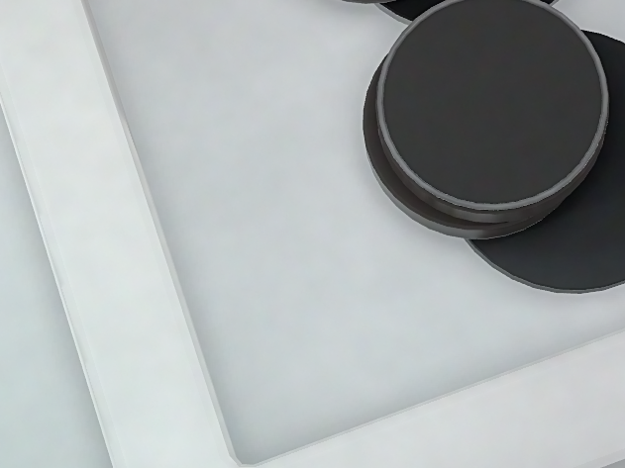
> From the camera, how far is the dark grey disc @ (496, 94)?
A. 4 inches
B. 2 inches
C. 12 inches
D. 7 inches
C
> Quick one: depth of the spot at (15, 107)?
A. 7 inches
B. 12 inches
B
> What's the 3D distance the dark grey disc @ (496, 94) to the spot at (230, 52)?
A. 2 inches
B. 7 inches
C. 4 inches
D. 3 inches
A
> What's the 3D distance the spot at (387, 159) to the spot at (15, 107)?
2 inches
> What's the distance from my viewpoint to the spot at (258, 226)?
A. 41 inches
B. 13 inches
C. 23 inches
B
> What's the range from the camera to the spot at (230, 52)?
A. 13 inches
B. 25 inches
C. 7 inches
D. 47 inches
A
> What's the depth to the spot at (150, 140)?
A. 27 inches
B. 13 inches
B
